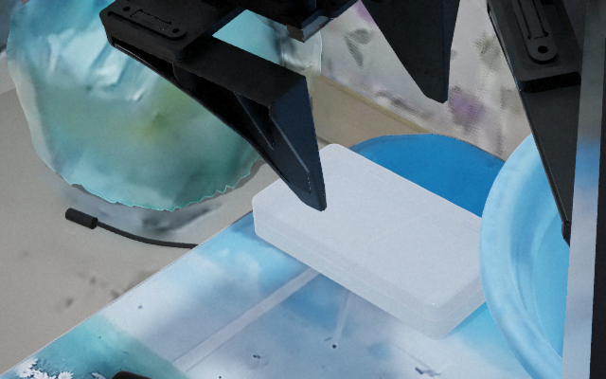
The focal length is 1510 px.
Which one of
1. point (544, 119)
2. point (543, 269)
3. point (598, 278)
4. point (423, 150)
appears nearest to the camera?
point (598, 278)

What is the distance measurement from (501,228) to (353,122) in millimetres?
1031

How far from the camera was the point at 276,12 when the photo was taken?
61.9 centimetres

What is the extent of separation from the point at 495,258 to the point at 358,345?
0.127 metres

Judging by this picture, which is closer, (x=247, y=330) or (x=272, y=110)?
(x=272, y=110)

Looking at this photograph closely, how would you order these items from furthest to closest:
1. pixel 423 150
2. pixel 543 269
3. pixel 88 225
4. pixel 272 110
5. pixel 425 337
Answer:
pixel 88 225, pixel 423 150, pixel 425 337, pixel 543 269, pixel 272 110

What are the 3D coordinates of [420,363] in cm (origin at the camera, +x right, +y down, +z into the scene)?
(5.4, 8.0, 69.3)

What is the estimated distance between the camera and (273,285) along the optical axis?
0.740 meters

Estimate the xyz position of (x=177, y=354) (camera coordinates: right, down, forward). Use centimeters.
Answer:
(-5.9, 7.7, 70.7)

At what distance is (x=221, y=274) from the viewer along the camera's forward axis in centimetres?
74.9

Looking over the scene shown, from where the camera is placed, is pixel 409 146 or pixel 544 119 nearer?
pixel 544 119

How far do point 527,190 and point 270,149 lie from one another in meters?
0.113

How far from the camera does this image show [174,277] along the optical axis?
74.9 centimetres

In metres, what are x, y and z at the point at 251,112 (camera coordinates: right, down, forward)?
(-0.022, -0.032, 0.634)

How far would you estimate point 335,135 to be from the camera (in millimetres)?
1675

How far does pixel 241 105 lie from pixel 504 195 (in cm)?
12.0

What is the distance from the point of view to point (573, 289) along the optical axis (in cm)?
16.9

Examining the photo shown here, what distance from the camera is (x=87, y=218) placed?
1606mm

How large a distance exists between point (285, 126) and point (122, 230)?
39.41 inches

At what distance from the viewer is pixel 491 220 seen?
0.615 m

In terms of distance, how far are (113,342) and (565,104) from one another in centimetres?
32.0

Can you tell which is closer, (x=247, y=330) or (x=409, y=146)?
(x=247, y=330)

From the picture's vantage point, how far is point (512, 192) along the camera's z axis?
63.1cm
